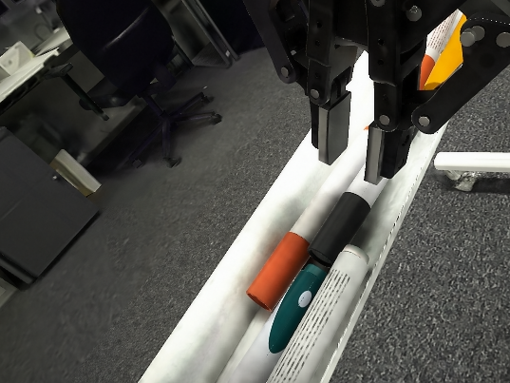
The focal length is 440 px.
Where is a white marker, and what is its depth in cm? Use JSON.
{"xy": [345, 287], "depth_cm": 21.7}
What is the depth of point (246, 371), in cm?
20.8
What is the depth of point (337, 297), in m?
0.214
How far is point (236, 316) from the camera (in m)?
0.250
